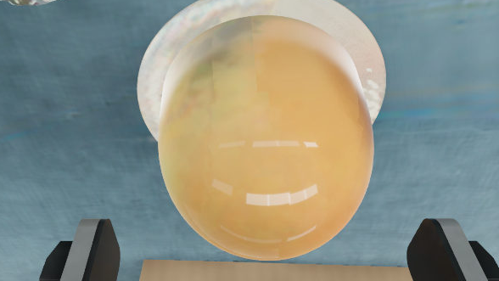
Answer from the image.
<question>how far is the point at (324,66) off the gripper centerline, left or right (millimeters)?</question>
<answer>17 millimeters right.</answer>
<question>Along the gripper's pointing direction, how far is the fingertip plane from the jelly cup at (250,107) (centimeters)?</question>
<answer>The jelly cup at (250,107): 1.0 centimeters.</answer>
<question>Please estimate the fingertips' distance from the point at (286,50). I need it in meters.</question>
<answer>0.049 meters from the fingertips.</answer>
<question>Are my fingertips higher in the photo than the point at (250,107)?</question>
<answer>No.</answer>
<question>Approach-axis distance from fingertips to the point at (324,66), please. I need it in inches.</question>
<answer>1.0 inches in the pointing direction.</answer>
